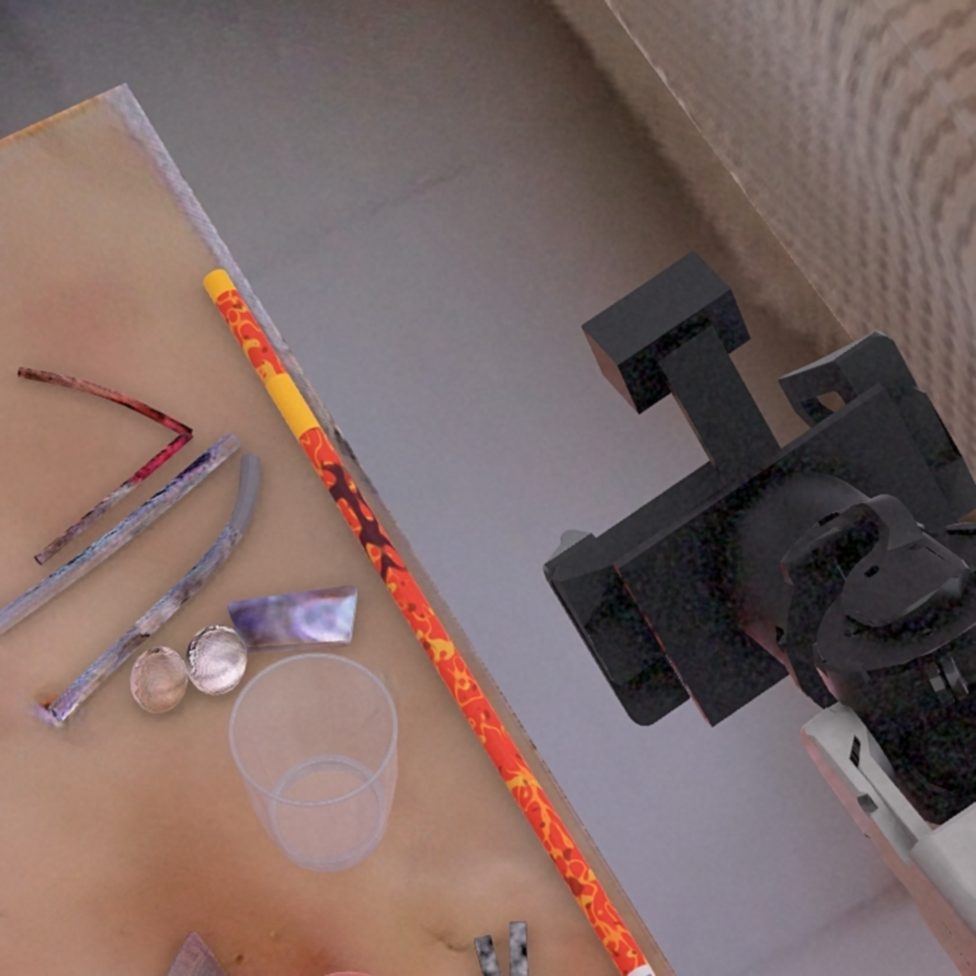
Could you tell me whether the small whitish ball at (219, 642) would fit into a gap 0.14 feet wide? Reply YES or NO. YES
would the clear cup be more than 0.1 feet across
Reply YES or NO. YES
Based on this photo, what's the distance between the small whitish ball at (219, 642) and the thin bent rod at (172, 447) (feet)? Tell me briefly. That's roughly 0.4 feet.
